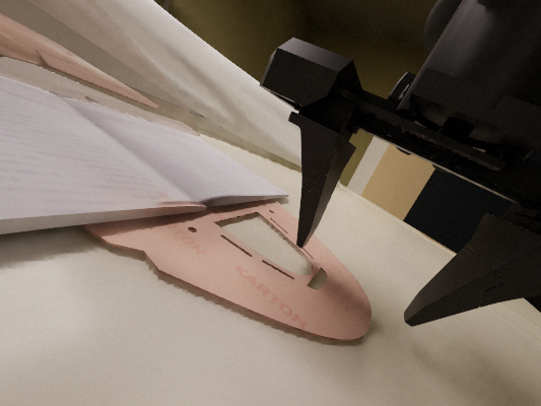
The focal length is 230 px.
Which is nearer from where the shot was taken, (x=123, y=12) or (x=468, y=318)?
(x=468, y=318)

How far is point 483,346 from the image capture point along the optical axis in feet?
0.564

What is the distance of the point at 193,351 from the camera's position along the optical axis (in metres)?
0.070

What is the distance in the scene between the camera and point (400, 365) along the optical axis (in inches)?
4.22

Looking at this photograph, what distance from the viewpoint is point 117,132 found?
0.607 feet

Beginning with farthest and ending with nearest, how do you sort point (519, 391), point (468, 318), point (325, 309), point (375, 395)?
point (468, 318) → point (519, 391) → point (325, 309) → point (375, 395)

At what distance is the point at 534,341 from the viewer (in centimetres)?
25.1

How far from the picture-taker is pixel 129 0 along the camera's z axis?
1.070 ft

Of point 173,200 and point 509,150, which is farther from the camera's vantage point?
point 173,200

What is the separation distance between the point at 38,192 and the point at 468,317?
324mm

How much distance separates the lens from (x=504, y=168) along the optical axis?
3.76 inches

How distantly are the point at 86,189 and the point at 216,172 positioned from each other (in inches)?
4.58

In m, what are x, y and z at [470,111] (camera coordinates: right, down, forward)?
(0.074, -0.034, 0.081)

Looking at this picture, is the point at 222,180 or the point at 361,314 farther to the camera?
the point at 222,180

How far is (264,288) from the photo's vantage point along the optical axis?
10.7cm

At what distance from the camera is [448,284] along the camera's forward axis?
4.24 inches

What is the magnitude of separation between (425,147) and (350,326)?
0.309 feet

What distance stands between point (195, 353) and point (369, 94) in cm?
13.3

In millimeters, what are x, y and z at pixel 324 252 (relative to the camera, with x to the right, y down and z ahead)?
(43, 39, 181)

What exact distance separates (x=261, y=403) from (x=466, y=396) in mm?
115

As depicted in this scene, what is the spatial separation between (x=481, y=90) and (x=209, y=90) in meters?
0.413

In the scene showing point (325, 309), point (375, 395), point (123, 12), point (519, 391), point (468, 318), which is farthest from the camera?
point (123, 12)

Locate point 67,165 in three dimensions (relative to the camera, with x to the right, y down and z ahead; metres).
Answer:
(-0.090, -0.017, 0.110)
